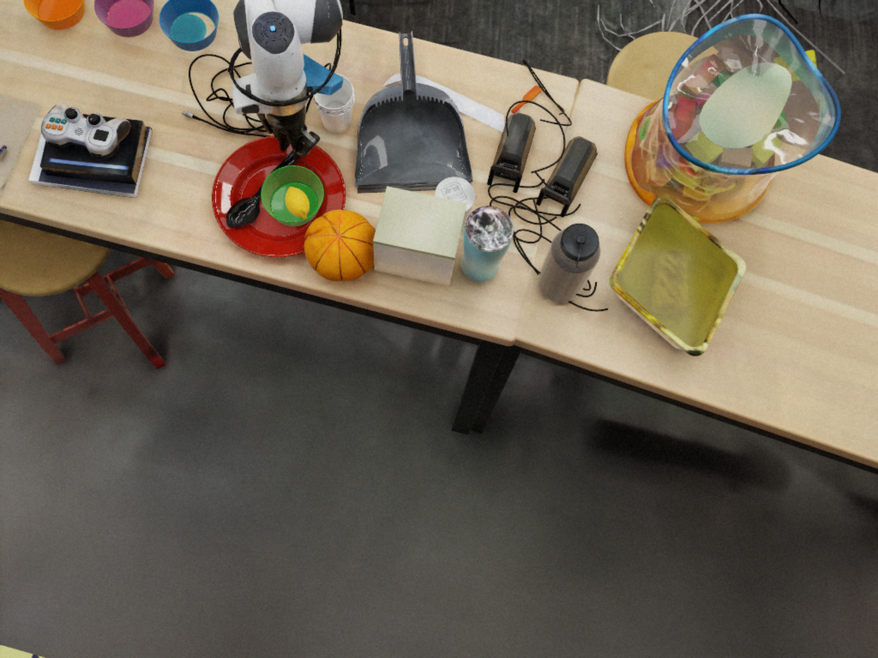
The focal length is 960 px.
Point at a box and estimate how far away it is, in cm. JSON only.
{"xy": [411, 218], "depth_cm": 173.0}
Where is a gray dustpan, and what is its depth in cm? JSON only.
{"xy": [395, 131], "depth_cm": 195.2}
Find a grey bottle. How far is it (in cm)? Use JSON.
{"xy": [572, 259], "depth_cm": 167.7}
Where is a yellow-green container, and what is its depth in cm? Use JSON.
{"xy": [688, 311], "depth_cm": 179.2}
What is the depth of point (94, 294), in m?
2.836
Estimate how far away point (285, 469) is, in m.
2.698
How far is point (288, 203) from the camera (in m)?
1.850
